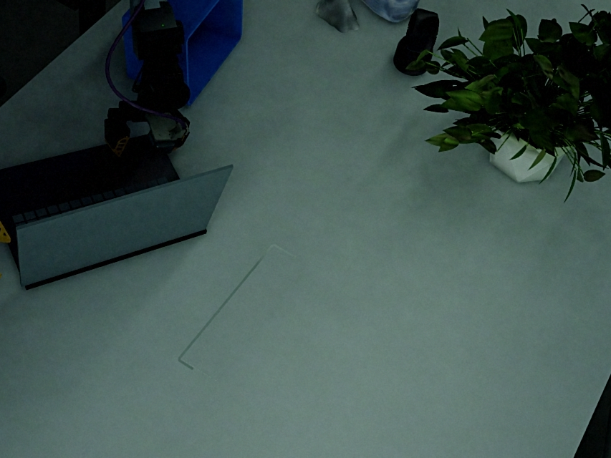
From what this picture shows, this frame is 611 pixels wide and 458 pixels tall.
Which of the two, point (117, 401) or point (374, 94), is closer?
point (117, 401)

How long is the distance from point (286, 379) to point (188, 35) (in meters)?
0.68

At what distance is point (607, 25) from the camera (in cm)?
204.2

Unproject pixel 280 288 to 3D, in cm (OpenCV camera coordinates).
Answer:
(-4.5, 10.6, 188.5)

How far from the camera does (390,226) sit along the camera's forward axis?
2006 mm

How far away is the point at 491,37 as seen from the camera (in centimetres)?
203.2

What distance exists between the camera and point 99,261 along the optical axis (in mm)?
1846

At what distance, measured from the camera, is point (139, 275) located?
1.86 meters

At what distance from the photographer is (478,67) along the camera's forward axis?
204.9 cm

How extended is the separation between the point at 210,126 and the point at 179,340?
19.59 inches

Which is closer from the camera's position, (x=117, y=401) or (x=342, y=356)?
(x=117, y=401)

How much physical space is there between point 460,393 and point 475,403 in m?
0.03

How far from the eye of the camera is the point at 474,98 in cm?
190.3

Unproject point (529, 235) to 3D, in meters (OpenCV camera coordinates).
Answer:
(0.435, 0.013, 2.042)

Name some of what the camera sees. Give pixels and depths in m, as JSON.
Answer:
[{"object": "green plant", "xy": [517, 137], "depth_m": 2.001}, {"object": "laptop computer", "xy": [87, 217], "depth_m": 1.638}]

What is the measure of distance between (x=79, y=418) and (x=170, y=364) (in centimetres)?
17.5

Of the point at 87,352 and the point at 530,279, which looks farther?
the point at 530,279

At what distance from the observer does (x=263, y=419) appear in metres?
1.73
